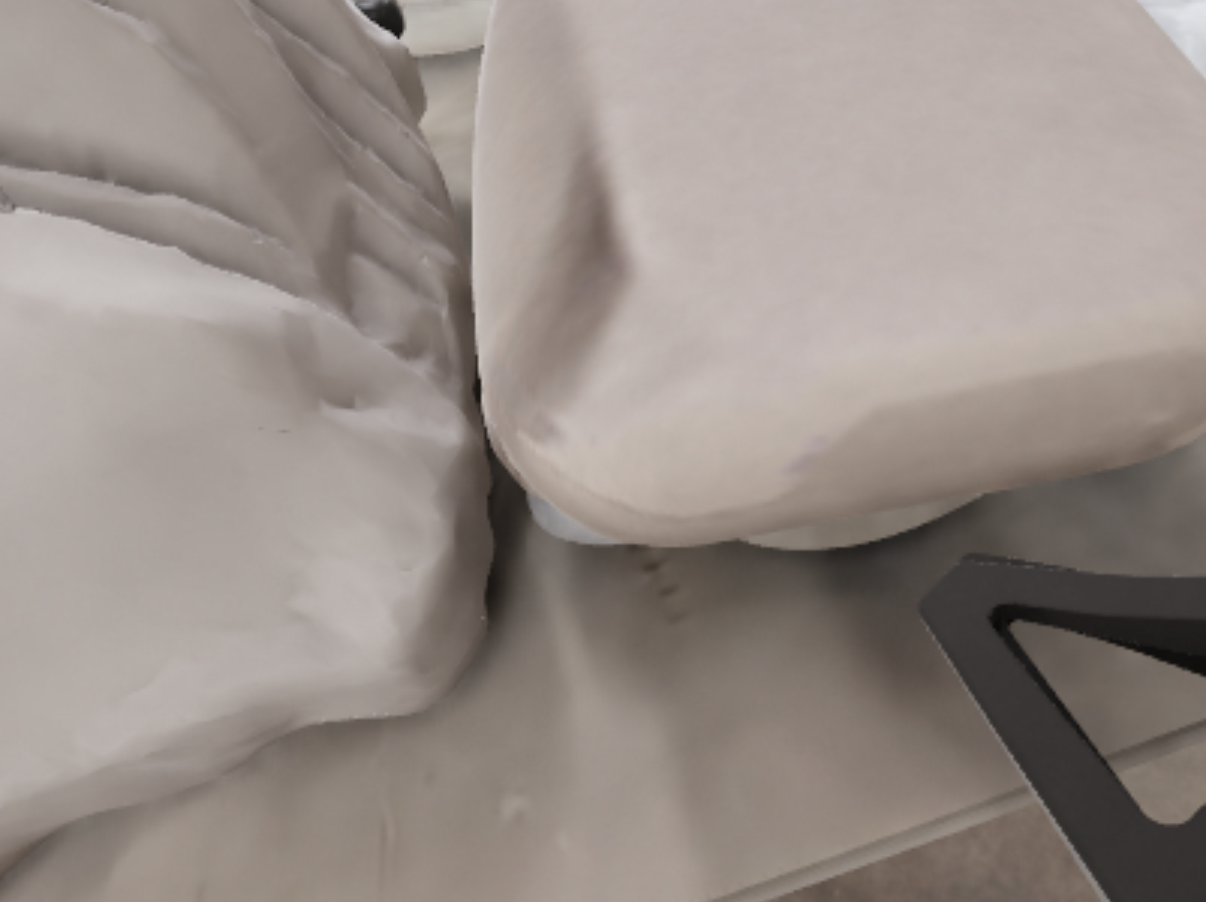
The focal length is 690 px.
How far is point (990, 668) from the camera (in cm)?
12.4
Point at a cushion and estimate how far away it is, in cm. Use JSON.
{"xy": [732, 257], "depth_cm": 17.2}
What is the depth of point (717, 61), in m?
0.21
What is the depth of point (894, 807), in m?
0.25
